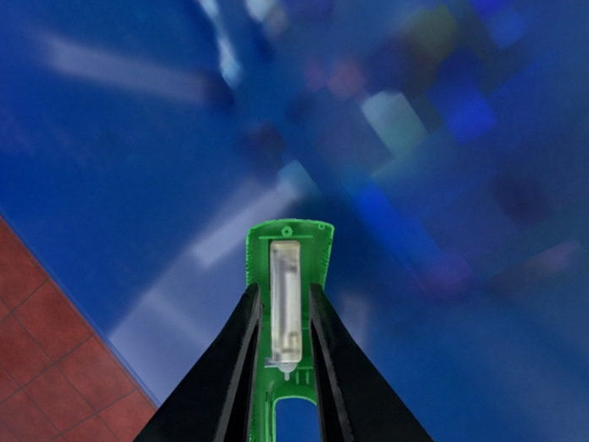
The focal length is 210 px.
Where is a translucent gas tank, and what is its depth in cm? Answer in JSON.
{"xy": [281, 337], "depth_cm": 9.5}
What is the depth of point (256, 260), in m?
0.106
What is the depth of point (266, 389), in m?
0.105
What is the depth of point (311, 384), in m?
0.105
